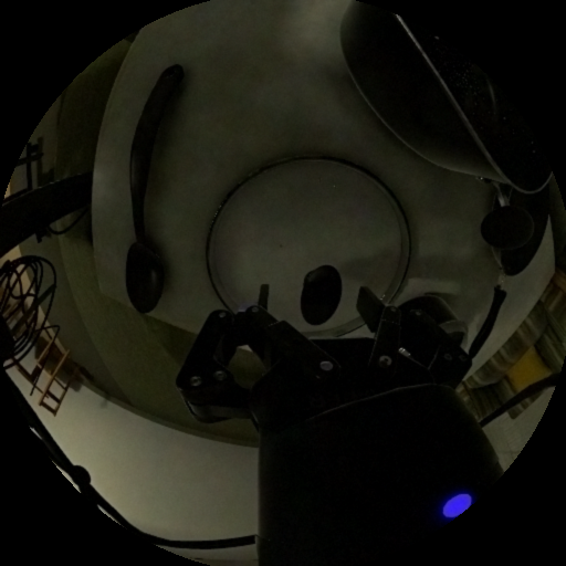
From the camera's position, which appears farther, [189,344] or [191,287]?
[189,344]

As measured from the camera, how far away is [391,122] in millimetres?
109

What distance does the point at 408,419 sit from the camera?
29mm

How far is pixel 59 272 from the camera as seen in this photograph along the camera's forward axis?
74.3 cm

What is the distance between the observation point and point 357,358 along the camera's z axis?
8.1 cm

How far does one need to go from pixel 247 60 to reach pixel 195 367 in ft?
0.79

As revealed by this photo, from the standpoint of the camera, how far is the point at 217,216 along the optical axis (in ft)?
0.58

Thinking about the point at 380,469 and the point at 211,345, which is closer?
the point at 380,469

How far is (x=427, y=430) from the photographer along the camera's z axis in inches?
0.98

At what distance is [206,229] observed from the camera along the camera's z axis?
199 millimetres

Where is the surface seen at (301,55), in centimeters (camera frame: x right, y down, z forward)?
(1.7, -20.7, 9.7)

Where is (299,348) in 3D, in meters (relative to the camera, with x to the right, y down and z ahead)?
(0.007, 0.027, 0.079)

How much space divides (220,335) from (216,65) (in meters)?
0.23

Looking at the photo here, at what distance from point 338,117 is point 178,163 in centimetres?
16.0

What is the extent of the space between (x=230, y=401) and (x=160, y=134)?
9.15 inches

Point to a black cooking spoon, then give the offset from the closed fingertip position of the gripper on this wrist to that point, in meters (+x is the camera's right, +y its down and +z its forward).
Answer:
(146, 297), offset (-0.209, 0.013, 0.056)

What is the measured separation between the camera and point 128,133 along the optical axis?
0.421ft

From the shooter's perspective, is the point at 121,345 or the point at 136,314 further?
the point at 121,345
